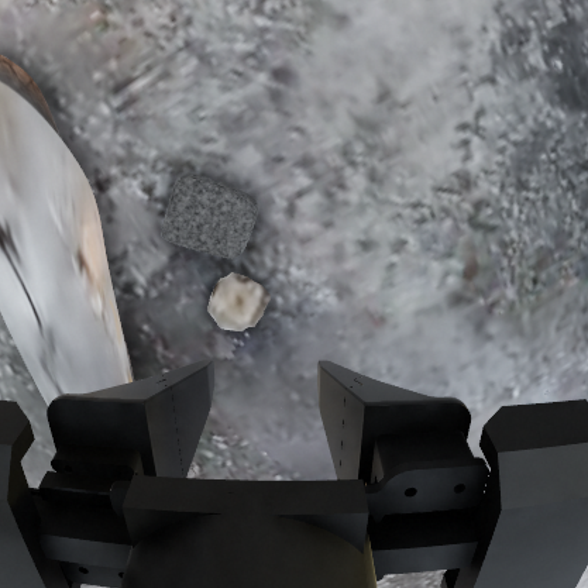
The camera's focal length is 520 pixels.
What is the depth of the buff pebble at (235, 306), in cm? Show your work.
Physical size ≈ 3.0 cm
Edge pixels: (225, 329), (249, 277)
Size in the image = √((249 - 225)² + (329 - 277)²) = 57 px
Distance from the camera = focal length × physical size / size in the image = 520 × 3.0 / 57 = 27.4 cm
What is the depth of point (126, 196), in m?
0.250
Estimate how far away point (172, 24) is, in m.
0.222
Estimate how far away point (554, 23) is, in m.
0.220
